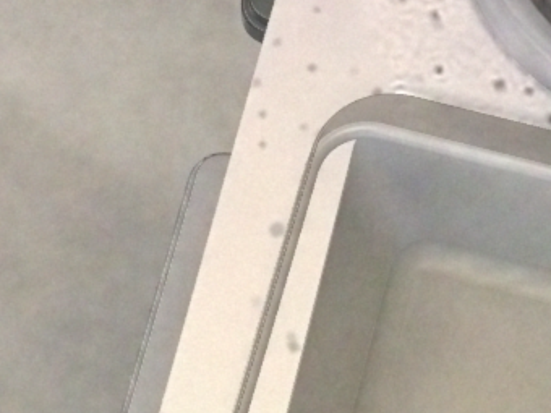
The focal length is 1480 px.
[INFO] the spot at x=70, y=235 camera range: 104.6cm.
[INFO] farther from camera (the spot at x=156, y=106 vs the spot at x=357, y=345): The spot at x=156, y=106.
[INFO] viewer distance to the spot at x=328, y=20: 43.0cm.
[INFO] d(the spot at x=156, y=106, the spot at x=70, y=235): 11.5cm.
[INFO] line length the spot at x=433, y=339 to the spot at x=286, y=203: 8.5cm.
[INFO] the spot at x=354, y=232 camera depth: 43.9cm.
